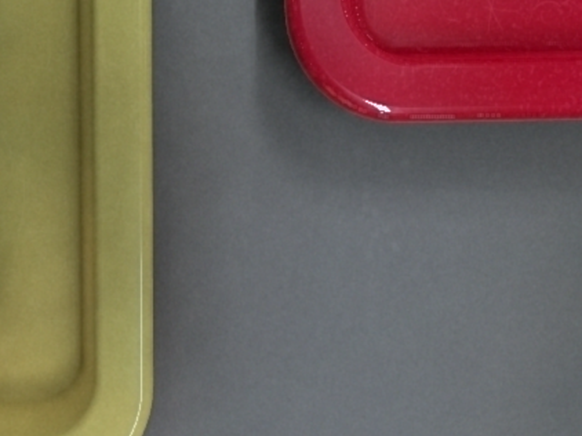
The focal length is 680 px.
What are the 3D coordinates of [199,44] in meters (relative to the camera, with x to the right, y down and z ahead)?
(-0.034, -0.060, 0.239)

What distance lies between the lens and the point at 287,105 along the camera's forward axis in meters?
0.24

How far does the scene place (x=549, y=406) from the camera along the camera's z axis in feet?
0.86

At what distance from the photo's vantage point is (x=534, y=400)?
26.1cm

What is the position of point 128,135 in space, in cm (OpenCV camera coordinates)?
(-5.0, -2.5, 20.3)

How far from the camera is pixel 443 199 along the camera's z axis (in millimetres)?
254

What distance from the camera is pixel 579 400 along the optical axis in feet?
0.86

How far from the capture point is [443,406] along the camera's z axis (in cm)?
25.5

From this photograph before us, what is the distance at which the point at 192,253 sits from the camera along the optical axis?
0.24 meters

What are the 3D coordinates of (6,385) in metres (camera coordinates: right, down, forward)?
(-0.102, 0.060, 0.224)

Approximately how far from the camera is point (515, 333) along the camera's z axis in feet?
0.85

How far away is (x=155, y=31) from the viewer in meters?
0.24
